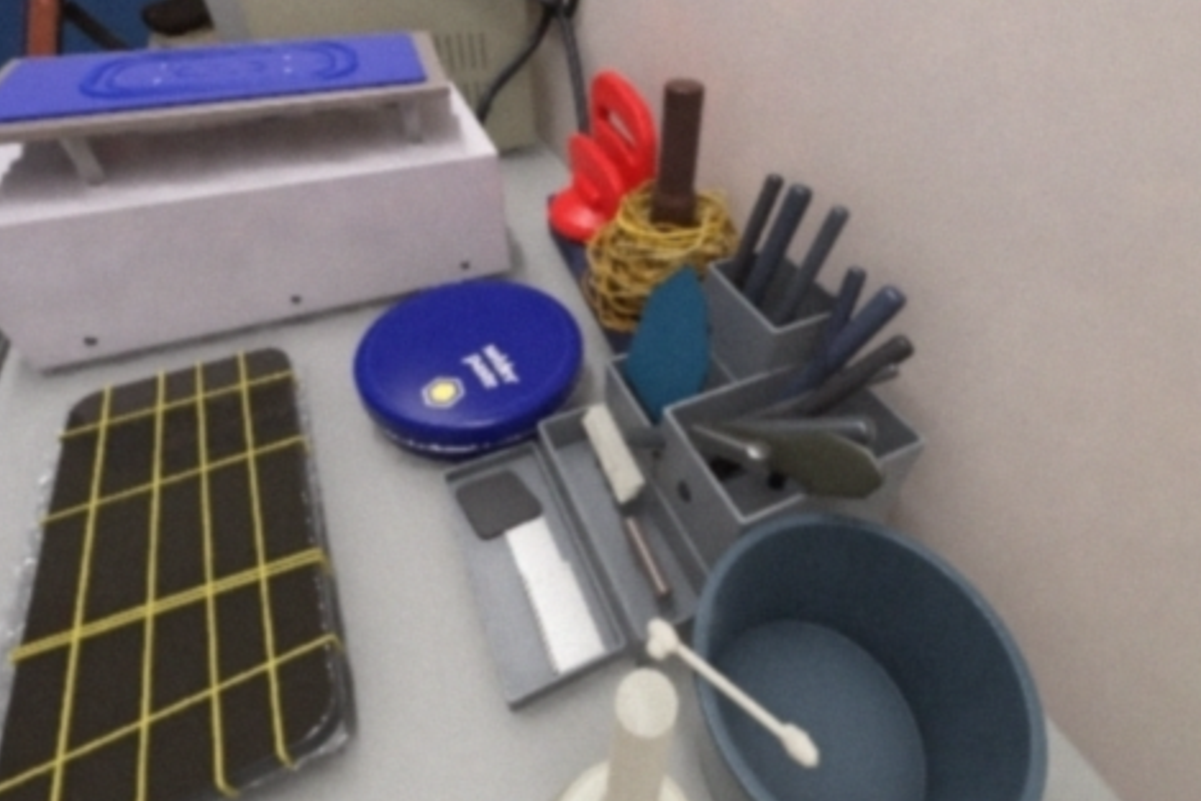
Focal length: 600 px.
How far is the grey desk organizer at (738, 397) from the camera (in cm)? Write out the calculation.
Physical size ≈ 16.4 cm
Opposite edges: (492, 650), (893, 286)
Size in the image = √((893 - 492)² + (650 - 286)²) = 542 px
Depth = focal length × physical size / size in the image = 600 × 16.4 / 542 = 18.2 cm
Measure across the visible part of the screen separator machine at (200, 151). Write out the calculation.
Physical size ≈ 12.5 cm
Opposite edges: (179, 49), (237, 327)
Size in the image = √((237 - 179)² + (327 - 49)²) = 284 px
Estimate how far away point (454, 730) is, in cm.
17.0
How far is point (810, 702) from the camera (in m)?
0.177
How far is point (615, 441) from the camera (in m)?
0.222
